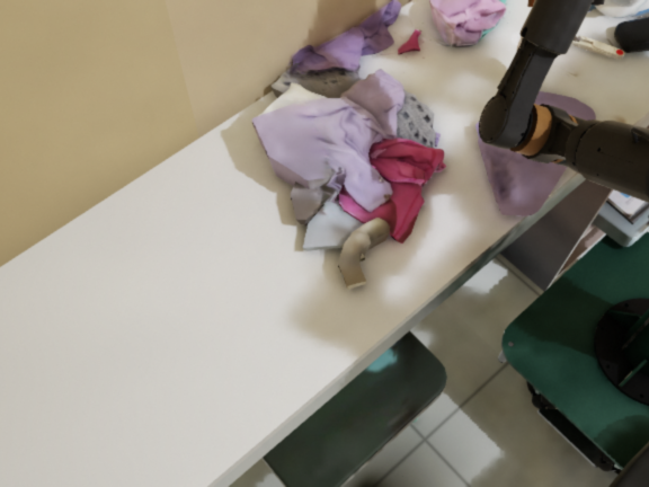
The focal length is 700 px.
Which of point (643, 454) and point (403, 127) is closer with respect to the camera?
point (403, 127)

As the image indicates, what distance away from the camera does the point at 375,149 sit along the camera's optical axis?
3.479 feet

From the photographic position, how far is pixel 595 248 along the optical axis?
166.1 centimetres

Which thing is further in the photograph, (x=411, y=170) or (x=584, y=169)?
(x=411, y=170)

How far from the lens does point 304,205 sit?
1028mm

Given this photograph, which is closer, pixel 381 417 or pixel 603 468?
pixel 381 417

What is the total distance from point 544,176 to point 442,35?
1.103ft

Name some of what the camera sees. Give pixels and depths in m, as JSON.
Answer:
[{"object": "bright pink garment", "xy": [401, 173], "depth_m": 1.044}, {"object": "cream cloth", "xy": [292, 93], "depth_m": 1.084}, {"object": "grey blue plastic tray", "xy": [619, 228], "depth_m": 1.607}, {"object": "pale lilac garment", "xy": [298, 143], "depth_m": 1.039}, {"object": "purple cloth", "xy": [349, 42], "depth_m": 1.190}]

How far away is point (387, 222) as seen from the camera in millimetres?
1012

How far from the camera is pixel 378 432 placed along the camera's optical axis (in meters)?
1.337

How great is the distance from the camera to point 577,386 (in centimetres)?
149.4

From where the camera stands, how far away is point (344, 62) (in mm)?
1163

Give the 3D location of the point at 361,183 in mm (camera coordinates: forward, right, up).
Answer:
(1038, 55, 89)

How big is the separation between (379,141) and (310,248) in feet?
0.663

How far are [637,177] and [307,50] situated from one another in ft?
2.044

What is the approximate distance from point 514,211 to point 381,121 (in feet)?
0.792

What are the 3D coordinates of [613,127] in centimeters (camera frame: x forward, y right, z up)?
(76.6, 31.6, 12.6)

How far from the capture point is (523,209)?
1.035 m
